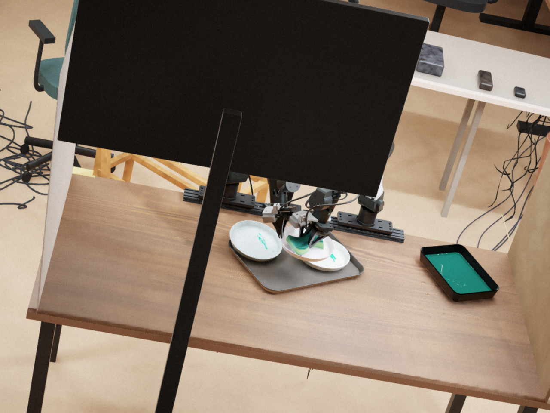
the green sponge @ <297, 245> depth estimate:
4.43m
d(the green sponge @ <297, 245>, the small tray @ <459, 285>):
0.62m
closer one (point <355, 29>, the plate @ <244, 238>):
point <355, 29>
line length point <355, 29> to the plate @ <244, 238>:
1.30m
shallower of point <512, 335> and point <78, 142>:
point <78, 142>
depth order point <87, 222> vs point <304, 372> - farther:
point <304, 372>
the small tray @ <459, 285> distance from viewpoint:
4.68m
